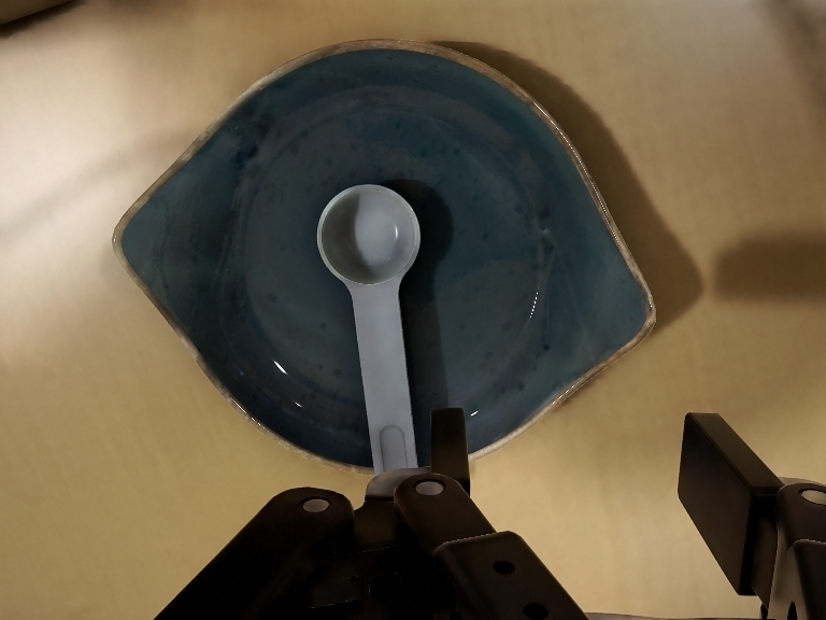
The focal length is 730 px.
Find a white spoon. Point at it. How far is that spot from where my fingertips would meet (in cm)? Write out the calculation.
Where the fingertips would meet: at (567, 444), depth ≈ 17.0 cm
White spoon: at (351, 237), depth ≈ 32.0 cm
Ahead = object depth − fingertip depth = 32.0 − 17.0 = 15.0 cm
Right of the fingertips ≈ -6.3 cm
Down from the fingertips ≈ -6.3 cm
Total distance = √(ahead² + right² + down²) = √(15.0² + (-6.3)² + (-6.3)²) = 17.4 cm
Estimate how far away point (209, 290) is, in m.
0.32
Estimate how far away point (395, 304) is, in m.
0.30
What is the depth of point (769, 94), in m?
0.32
